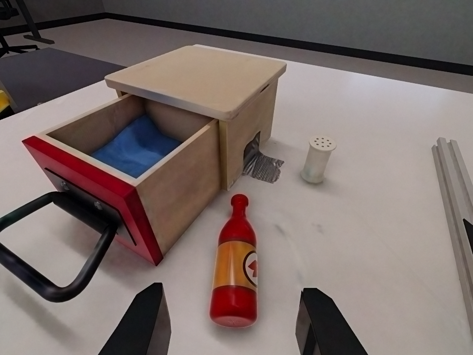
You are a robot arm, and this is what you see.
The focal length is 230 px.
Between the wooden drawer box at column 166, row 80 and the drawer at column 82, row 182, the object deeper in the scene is the wooden drawer box.
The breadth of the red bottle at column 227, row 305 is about 3.2 cm.
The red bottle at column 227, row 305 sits 14.9 cm from the camera.
